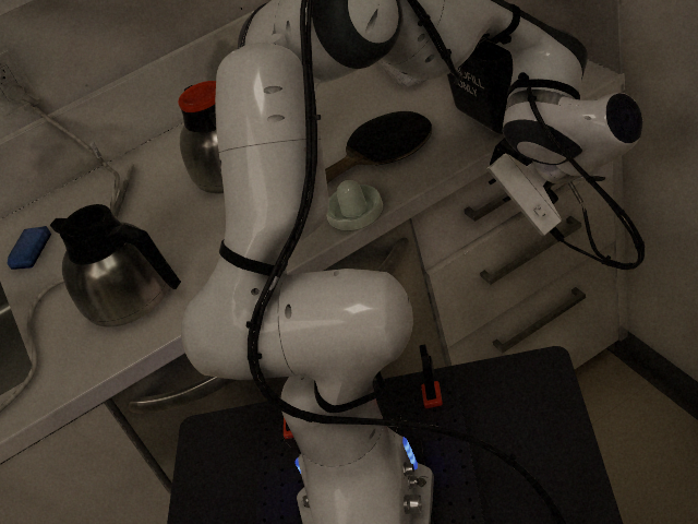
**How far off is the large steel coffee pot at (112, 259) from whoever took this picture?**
About 4.4 feet.

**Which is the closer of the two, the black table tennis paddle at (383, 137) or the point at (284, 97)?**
The point at (284, 97).

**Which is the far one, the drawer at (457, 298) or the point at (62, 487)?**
The drawer at (457, 298).

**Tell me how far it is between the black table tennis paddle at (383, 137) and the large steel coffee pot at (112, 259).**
About 1.9 feet.

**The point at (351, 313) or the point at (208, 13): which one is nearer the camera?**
The point at (351, 313).

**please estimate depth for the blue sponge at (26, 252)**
About 5.3 feet.

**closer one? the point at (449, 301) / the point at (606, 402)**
The point at (449, 301).

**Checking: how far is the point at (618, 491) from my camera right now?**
About 6.3 feet.

